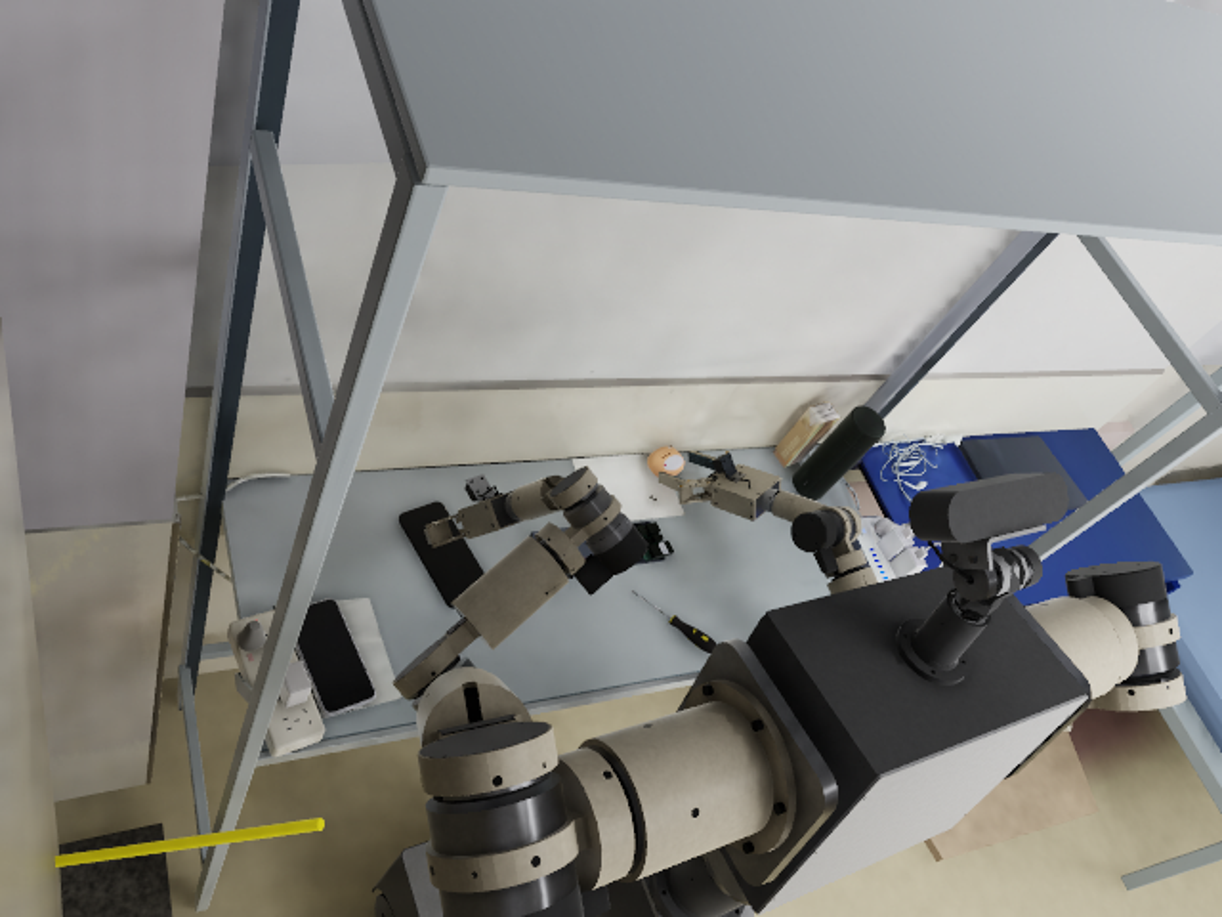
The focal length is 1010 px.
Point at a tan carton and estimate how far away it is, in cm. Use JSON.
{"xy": [821, 413], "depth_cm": 174.5}
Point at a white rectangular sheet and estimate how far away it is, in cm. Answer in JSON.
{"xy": [369, 642], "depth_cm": 133.4}
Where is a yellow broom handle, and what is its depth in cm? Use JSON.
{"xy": [285, 828], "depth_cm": 120.1}
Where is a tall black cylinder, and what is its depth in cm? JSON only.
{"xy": [823, 463], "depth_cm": 173.6}
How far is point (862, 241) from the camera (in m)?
1.436
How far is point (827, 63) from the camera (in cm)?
75.3
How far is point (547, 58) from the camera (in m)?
0.613
